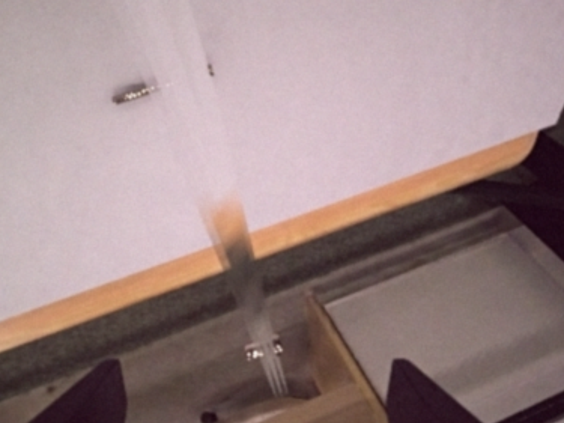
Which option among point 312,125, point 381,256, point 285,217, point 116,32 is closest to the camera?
point 116,32

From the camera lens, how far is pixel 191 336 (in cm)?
158.5

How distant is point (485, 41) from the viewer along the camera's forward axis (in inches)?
17.80

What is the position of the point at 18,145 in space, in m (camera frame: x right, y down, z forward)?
(-0.177, -0.045, 0.340)

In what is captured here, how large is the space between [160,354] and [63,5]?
142.2 cm

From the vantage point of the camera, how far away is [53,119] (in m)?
0.34

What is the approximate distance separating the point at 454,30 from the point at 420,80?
0.05m

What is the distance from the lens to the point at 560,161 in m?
1.45

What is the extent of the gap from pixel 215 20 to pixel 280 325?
1493 millimetres

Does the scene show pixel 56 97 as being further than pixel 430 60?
No

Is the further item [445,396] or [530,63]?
[530,63]

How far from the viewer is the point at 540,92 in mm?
523

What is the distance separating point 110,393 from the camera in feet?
0.31

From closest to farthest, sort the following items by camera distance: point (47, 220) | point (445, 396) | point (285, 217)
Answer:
point (445, 396) → point (47, 220) → point (285, 217)

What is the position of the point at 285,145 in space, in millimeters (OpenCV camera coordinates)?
(2, -55, 433)

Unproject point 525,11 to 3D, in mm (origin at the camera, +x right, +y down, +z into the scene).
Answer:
(204, -168, 450)

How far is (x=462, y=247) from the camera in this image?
6.205 feet

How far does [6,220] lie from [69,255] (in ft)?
0.20

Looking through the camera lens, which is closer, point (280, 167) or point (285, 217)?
point (280, 167)

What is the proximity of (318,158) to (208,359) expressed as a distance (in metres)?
1.38

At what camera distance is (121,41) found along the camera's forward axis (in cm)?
32.7

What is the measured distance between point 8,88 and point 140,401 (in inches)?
62.42

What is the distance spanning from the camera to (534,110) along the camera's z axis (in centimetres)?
53.7
